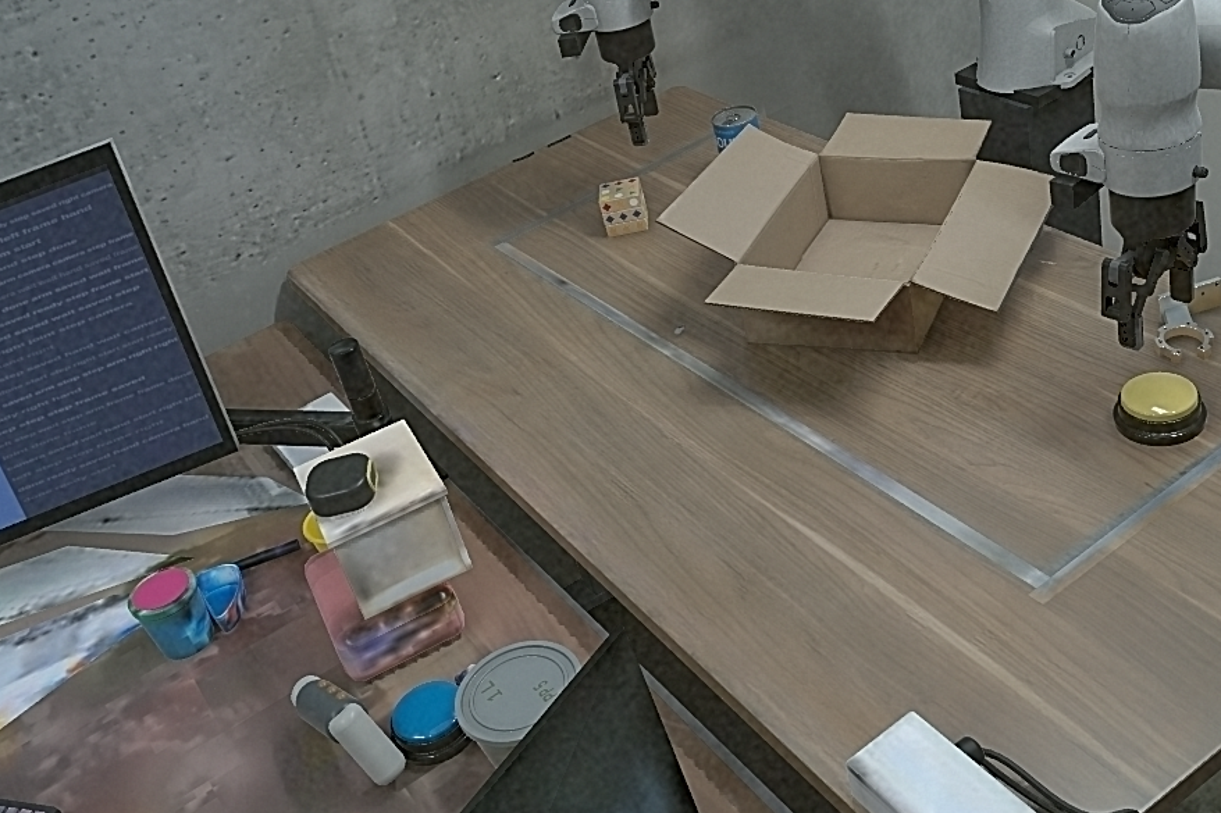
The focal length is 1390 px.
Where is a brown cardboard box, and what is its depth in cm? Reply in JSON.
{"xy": [897, 230], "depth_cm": 178.5}
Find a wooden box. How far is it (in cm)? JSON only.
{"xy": [416, 535], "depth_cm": 139.2}
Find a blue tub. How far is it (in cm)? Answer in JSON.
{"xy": [153, 605], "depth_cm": 146.9}
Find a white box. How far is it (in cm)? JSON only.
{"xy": [957, 809], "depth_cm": 99.7}
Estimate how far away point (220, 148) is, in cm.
198.2
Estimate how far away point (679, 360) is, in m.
1.65
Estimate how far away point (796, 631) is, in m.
1.24
